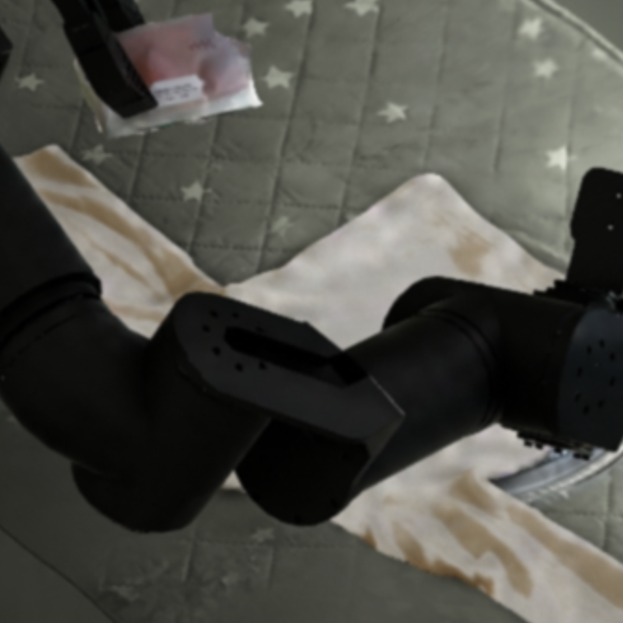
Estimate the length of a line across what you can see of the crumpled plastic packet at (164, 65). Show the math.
Real span ≈ 7.6 cm
Edge pixels: (155, 20), (176, 124)
Apparent span = sqrt((176 - 155)^2 + (124 - 20)^2) = 106 px
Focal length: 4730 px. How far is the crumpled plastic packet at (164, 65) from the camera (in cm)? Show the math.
Depth = focal length * real span / apparent span = 4730 * 7.6 / 106 = 339.1 cm
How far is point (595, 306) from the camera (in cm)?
277.2
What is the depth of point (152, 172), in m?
3.468
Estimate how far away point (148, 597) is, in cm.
311.9
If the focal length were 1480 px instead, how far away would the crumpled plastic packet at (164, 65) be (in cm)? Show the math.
Depth = focal length * real span / apparent span = 1480 * 7.6 / 106 = 106.1 cm
